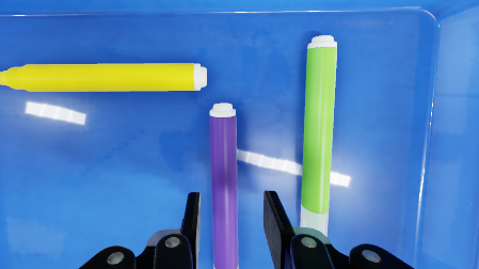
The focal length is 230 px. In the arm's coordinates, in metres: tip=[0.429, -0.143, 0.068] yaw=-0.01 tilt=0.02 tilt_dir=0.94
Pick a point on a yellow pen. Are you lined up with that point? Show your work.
Yellow pen: at (186, 81)
Where the gripper would land: (230, 201)
Gap right in the image: about -0.024 m
Gap up in the image: about 0.069 m
Image right, in the arm's axes = (cos(yaw), sin(yaw)) = (cos(-0.01), sin(-0.01)) = (1.000, -0.010)
Image up, in the arm's axes = (-sin(yaw), cos(yaw)) = (0.010, 1.000)
Move = gap right * image right + gap up * image up = -0.024 * (1.000, -0.010) + 0.069 * (0.010, 1.000) = (-0.023, 0.069) m
New position = tip + move = (0.429, -0.143) + (-0.023, 0.069) = (0.406, -0.074) m
Distance to move = sqrt((-0.023)^2 + 0.069^2) = 0.073 m
Lined up (within 0.02 m)? 0.073 >= 0.02, so no
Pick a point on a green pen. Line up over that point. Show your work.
Green pen: at (323, 99)
Where the gripper would land: (230, 201)
Gap right in the image: about 0.050 m
Gap up in the image: about 0.059 m
Image right, in the arm's axes = (cos(yaw), sin(yaw)) = (cos(-0.01), sin(-0.01)) = (1.000, -0.010)
Image up, in the arm's axes = (-sin(yaw), cos(yaw)) = (0.010, 1.000)
Move = gap right * image right + gap up * image up = 0.050 * (1.000, -0.010) + 0.059 * (0.010, 1.000) = (0.051, 0.058) m
New position = tip + move = (0.429, -0.143) + (0.051, 0.058) = (0.480, -0.085) m
Distance to move = sqrt(0.051^2 + 0.058^2) = 0.077 m
Lined up before moving (within 0.02 m)? 0.077 >= 0.02, so no
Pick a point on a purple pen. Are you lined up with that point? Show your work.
Purple pen: at (222, 115)
Where the gripper would land: (230, 201)
Gap right in the image: about -0.004 m
Gap up in the image: about 0.050 m
Image right, in the arm's axes = (cos(yaw), sin(yaw)) = (cos(-0.01), sin(-0.01)) = (1.000, -0.010)
Image up, in the arm's axes = (-sin(yaw), cos(yaw)) = (0.010, 1.000)
Move = gap right * image right + gap up * image up = -0.004 * (1.000, -0.010) + 0.050 * (0.010, 1.000) = (-0.004, 0.050) m
New position = tip + move = (0.429, -0.143) + (-0.004, 0.050) = (0.425, -0.093) m
Distance to move = sqrt((-0.004)^2 + 0.050^2) = 0.050 m
Lined up (within 0.02 m)? 0.050 >= 0.02, so no
